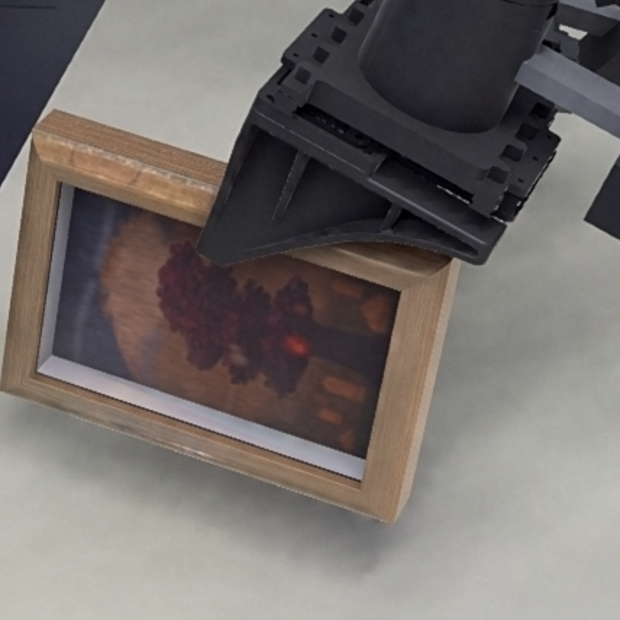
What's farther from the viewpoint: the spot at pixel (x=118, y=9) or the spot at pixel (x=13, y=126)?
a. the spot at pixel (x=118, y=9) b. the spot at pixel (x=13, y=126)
b.
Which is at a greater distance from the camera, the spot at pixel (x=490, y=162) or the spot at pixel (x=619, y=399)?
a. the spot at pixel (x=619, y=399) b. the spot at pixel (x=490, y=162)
a.
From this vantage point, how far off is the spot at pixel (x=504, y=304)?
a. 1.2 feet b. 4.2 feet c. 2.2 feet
b.
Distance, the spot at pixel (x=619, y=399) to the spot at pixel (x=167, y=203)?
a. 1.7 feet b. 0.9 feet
b.
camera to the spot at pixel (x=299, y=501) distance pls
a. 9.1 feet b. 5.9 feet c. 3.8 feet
c.
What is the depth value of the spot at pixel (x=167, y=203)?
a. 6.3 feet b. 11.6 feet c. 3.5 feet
c.
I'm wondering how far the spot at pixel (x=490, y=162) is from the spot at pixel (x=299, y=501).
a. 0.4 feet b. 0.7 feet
b.
